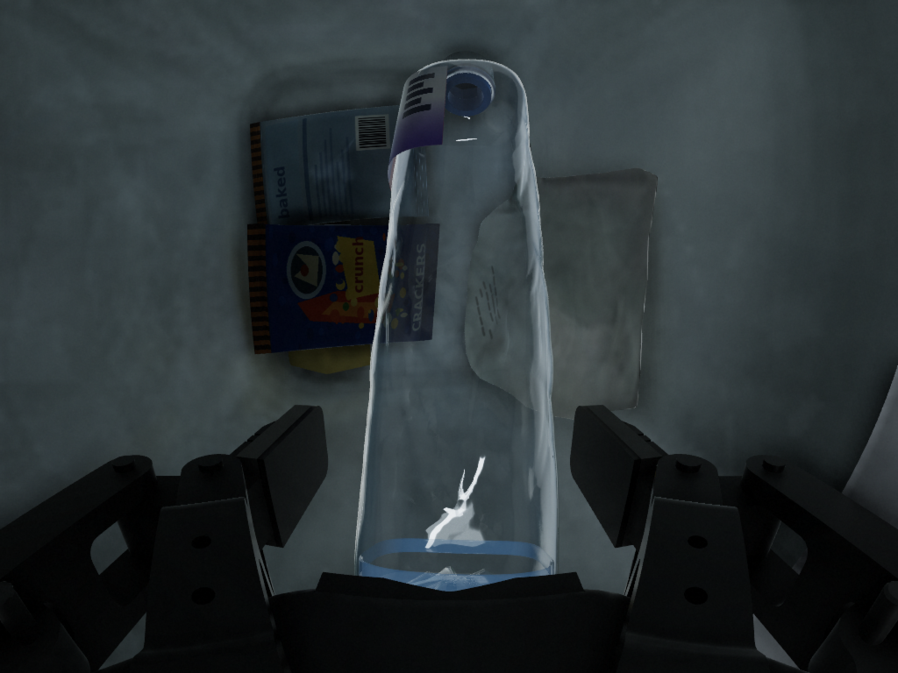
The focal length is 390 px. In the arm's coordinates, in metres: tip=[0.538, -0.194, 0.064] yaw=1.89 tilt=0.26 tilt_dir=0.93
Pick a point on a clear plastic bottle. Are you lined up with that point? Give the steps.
Clear plastic bottle: pixel (460, 175)
Spot straight below the gripper: (433, 378)
Offset right in the image: about 0.011 m
Offset up in the image: about 0.071 m
Image right, in the arm's axes = (cos(yaw), sin(yaw)) = (cos(1.89), sin(1.89)) = (-0.314, 0.949)
Image up, in the arm's axes = (-sin(yaw), cos(yaw)) = (-0.949, -0.314)
Move = offset right * image right + offset up * image up = 0.011 * (-0.314, 0.949) + 0.071 * (-0.949, -0.314) = (-0.071, -0.012) m
Goal = tip + move = (0.538, -0.194) + (-0.071, -0.012) = (0.467, -0.206) m
Length of the move = sqrt((-0.071)^2 + (-0.012)^2) = 0.072 m
Lined up (within 0.02 m)? 0.072 >= 0.02, so no
